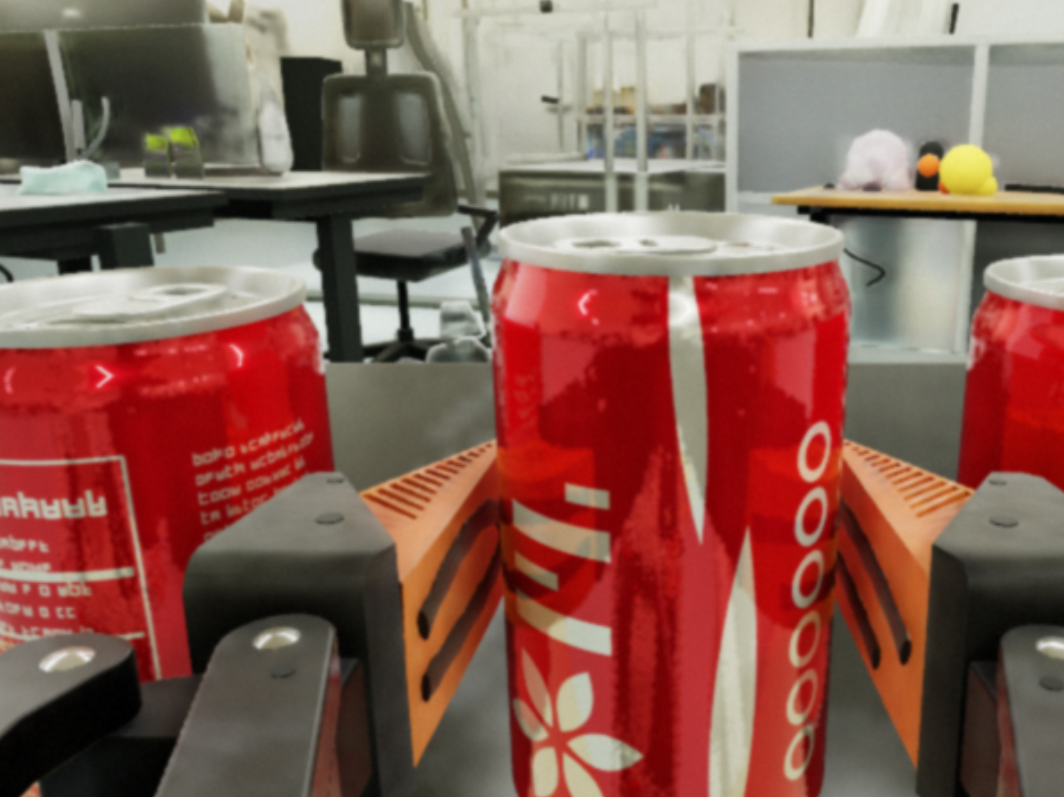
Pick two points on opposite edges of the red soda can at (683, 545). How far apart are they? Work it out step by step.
Actual size ~ 5.1 cm
Edge pixels: (501, 545), (836, 545)
Size in pixels = 836 - 501 = 335 px
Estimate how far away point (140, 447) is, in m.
0.128
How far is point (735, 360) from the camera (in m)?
0.120
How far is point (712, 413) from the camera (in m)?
0.121
